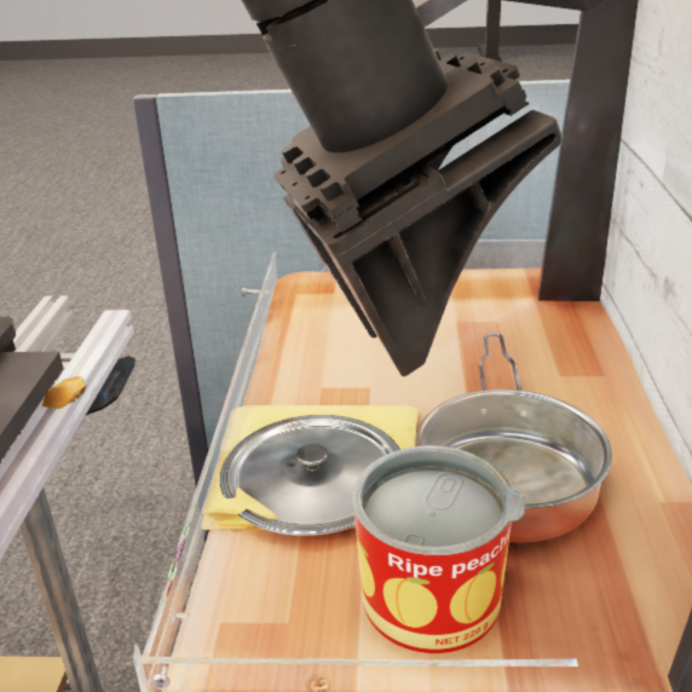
Depth estimate for the silver container at (532, 449), please. I need it in cm. Just the number.
43.7

Please report the distance between the lens and the surface at (386, 105). I need it in cm. Just the number.
29.7

I need to know which is nearer the camera, the surface at (419, 345) or the surface at (410, 133).
surface at (410, 133)

The silver container at (532, 449) is how far from the surface at (11, 587) (cm)? Just the number.
87.9

Is the surface at (638, 584) located more distant from the camera compared to the surface at (420, 142)? Yes or no?
yes

what is distance between the surface at (420, 142) and the surface at (386, 105)
I need it in cm. Just the number.
1.8

Compute the depth of the surface at (501, 194) in camera coordinates. I need it in cm. Just the number.
31.4

